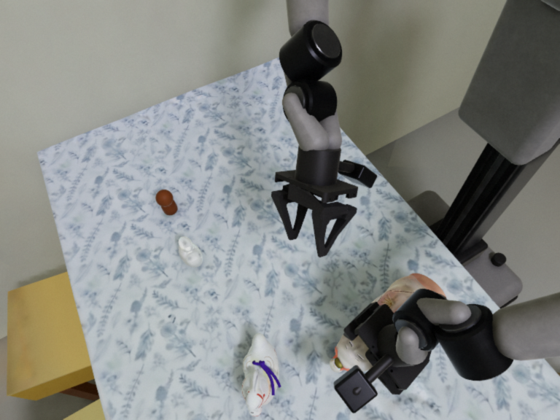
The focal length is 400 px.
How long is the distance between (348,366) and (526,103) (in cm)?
51.3

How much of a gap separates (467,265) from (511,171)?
53.2cm

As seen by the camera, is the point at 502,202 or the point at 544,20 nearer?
the point at 544,20

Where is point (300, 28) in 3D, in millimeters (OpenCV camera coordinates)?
(25, -230, 502)

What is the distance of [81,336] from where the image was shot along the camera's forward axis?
105.1 centimetres

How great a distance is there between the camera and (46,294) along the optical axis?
3.674 feet

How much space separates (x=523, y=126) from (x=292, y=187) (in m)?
0.43

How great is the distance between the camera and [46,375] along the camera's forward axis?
1004 millimetres

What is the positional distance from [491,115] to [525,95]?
0.08 metres

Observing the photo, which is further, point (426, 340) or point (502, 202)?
point (502, 202)

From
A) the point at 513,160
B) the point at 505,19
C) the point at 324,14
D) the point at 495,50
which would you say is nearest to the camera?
the point at 324,14

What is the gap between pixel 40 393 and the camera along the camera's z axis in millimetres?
1055

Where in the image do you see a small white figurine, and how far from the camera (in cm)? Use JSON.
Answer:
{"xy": [194, 254], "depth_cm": 76.4}

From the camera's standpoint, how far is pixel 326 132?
0.50 metres

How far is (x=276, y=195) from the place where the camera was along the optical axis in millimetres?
552

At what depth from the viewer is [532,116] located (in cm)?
64.3

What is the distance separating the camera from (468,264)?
4.368 ft

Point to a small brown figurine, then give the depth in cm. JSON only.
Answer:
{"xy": [162, 196], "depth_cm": 81.5}

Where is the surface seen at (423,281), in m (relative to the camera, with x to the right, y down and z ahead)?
(0.246, 0.122, 0.678)
